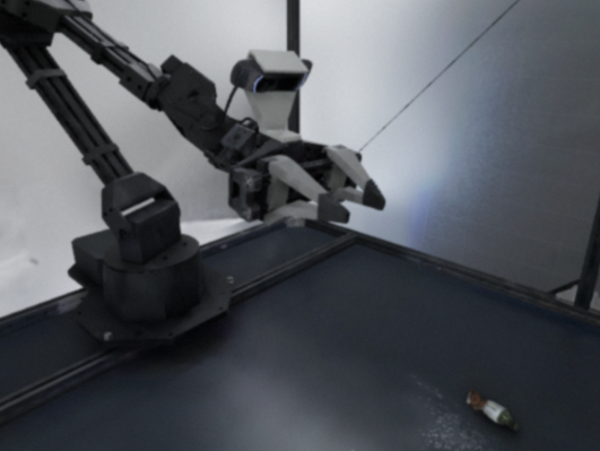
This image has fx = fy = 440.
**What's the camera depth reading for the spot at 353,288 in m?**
The spot at 353,288 sits about 0.745 m away.

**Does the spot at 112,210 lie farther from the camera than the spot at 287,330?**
Nope

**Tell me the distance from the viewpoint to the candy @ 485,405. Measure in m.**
Close to 0.485 m.

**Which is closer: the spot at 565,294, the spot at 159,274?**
I'd say the spot at 159,274.

